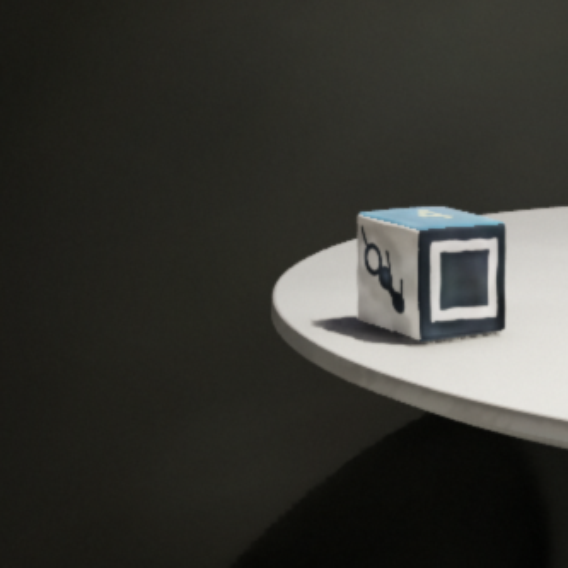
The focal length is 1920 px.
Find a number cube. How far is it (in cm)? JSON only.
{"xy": [411, 268], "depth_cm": 132.7}
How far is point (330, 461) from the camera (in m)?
2.077
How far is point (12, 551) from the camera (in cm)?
196.7
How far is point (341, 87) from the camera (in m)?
2.013
